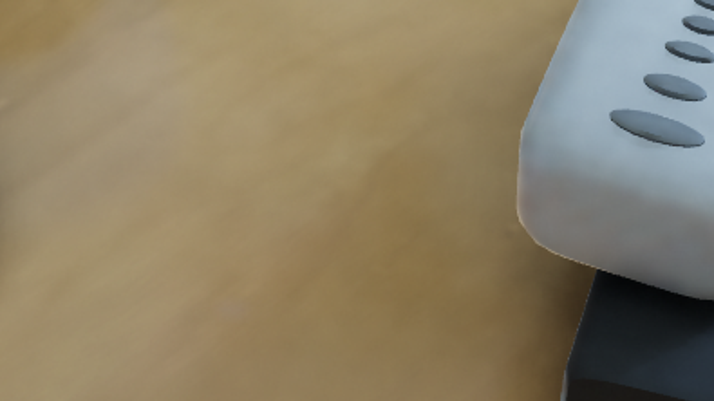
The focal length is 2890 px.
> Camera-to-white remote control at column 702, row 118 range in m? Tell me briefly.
Estimated at 0.515 m.
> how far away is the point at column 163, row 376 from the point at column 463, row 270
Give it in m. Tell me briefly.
About 0.063 m.
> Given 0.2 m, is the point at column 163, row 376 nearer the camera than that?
nope
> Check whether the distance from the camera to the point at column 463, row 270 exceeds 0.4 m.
yep
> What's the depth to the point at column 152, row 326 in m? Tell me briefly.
The point at column 152, row 326 sits about 0.555 m away.
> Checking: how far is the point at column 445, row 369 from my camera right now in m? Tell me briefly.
About 0.550 m from the camera.
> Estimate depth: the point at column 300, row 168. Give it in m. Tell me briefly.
Around 0.582 m.
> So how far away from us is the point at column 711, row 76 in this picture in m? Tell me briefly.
Depth: 0.521 m.
